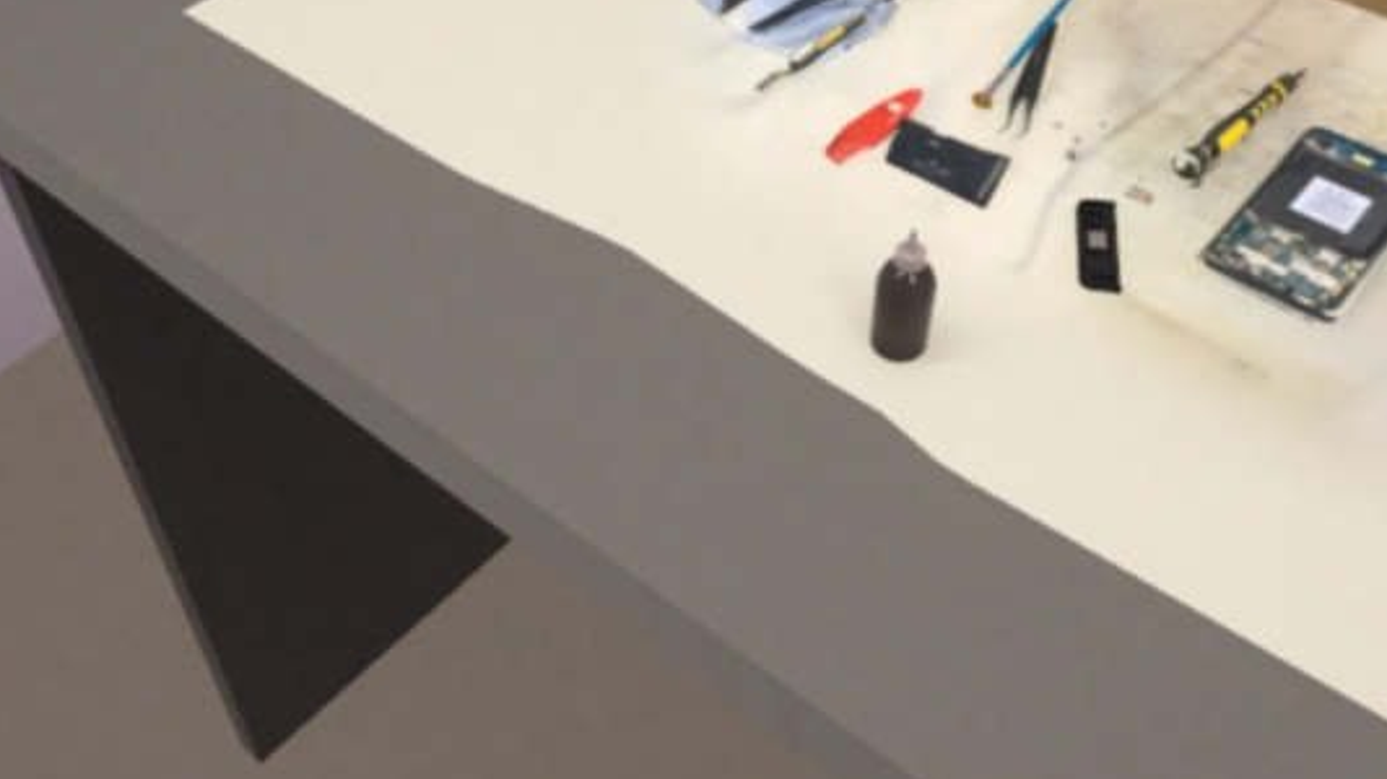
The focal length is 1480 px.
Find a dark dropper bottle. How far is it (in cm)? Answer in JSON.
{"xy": [902, 292], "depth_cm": 67.2}
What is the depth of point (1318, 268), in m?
0.737
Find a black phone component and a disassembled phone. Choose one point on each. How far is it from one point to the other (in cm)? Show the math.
Black phone component: at (1089, 245), depth: about 75.5 cm
Disassembled phone: at (1320, 219), depth: about 76.8 cm
Gap across the image: about 12.4 cm
Depth gap = 76.8 - 75.5 = 1.3 cm
Total distance = sqrt(gap across the image^2 + depth gap^2) = sqrt(12.4^2 + 1.3^2) = 12.5 cm
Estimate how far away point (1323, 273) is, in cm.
73.4
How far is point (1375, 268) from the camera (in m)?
0.744
